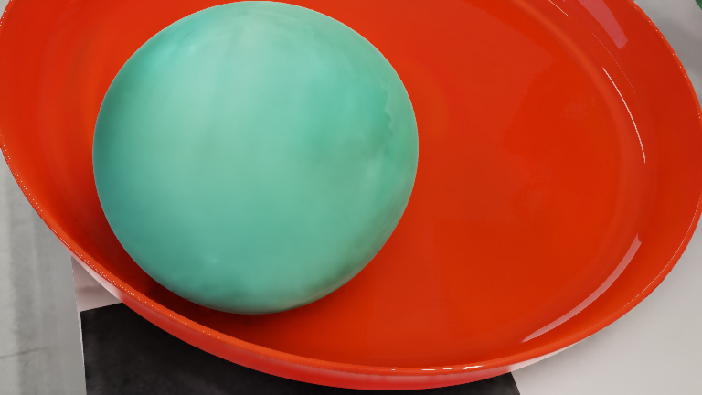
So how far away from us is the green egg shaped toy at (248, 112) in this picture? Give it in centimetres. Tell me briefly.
It's 13 centimetres away.
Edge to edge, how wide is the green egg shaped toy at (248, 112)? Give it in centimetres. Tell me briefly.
Best guess: 6 centimetres.
